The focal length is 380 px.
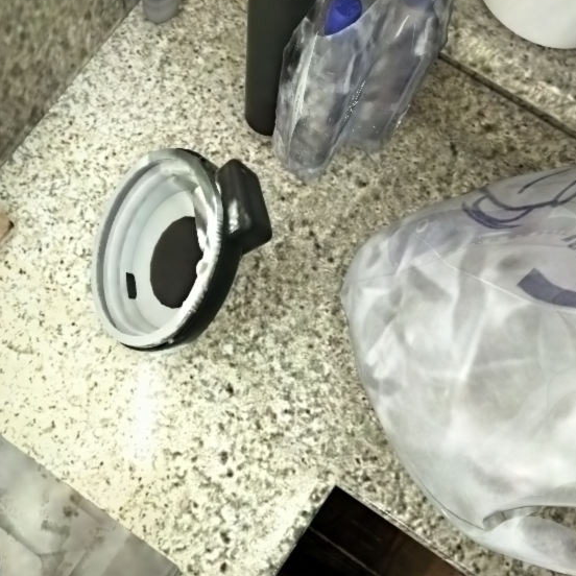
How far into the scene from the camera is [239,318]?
496 millimetres

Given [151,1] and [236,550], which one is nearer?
[236,550]

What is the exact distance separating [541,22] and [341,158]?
0.222m

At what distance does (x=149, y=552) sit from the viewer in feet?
1.614

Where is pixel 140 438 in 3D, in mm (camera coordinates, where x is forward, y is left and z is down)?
(422, 186, 188)

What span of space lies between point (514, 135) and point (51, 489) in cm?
81.5

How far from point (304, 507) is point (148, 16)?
706mm

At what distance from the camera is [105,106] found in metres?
0.576

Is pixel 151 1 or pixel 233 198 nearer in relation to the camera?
pixel 233 198

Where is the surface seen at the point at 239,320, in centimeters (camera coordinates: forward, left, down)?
(49.5, 7.0, 4.9)

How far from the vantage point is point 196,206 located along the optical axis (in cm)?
39.6

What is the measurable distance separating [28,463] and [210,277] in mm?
471

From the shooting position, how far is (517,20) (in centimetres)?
52.3

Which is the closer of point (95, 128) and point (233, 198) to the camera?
point (233, 198)

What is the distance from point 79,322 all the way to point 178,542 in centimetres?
30.2

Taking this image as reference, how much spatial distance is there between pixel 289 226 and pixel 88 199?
10.78 inches

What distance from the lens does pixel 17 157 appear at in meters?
0.530

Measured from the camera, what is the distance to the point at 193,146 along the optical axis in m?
0.573

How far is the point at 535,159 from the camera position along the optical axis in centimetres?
59.0

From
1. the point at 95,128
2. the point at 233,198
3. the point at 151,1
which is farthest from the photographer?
the point at 151,1

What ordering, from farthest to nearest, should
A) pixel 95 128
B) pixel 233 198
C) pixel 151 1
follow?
1. pixel 151 1
2. pixel 95 128
3. pixel 233 198

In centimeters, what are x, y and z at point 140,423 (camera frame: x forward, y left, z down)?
(42.9, 18.8, 17.0)

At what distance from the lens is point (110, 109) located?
1.888ft
